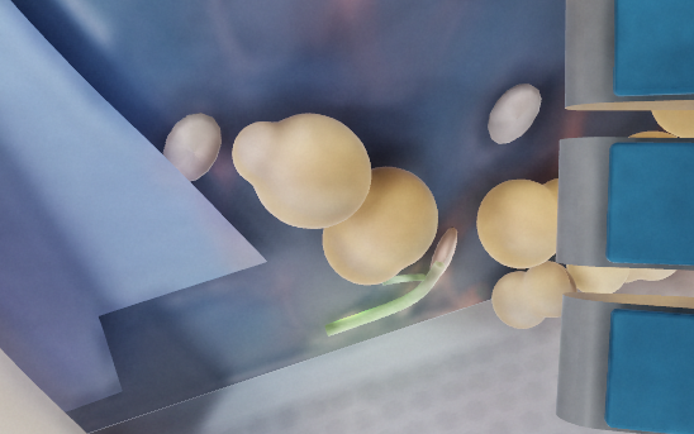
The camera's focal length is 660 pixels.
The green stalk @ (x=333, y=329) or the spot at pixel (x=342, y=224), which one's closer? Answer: The spot at pixel (x=342, y=224).
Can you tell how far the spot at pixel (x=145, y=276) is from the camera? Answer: 19 cm.
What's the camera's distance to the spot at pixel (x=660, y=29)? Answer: 12 cm.
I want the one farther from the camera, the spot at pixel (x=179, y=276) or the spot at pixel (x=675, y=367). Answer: The spot at pixel (x=179, y=276).
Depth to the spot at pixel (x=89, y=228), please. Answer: 18 cm.
